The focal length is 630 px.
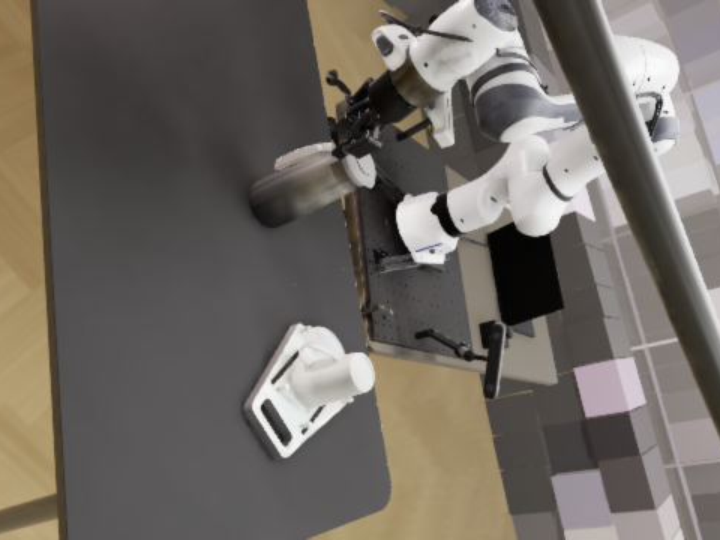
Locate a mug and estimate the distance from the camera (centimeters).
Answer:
[345, 374], 106.2 centimeters

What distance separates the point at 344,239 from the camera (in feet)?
4.67

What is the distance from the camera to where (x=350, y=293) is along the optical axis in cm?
138.3

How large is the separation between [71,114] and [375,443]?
82.3 centimetres

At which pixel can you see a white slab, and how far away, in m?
(269,389), 1.075 m

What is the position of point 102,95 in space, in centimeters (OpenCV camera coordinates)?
(-39.8, -27.1, 100.0)

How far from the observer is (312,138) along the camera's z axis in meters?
1.44

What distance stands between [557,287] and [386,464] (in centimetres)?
88.8

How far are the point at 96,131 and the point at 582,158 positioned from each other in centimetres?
91.6

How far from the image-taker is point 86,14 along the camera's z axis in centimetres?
102.0

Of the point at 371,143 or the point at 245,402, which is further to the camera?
the point at 245,402

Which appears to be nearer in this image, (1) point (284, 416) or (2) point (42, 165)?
(2) point (42, 165)

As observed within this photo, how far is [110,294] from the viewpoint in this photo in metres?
0.91

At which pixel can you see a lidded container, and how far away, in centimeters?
[282,194], 115.2 centimeters

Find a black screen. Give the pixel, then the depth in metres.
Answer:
(519, 269), 2.036 metres

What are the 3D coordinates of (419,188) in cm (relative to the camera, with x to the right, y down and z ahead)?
(17.1, -23.5, 180.8)

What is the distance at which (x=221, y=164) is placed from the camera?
1.17 meters

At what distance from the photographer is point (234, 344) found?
1070 mm

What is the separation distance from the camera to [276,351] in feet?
3.74

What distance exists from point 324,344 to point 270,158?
15.50 inches

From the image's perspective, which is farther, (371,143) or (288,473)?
(288,473)
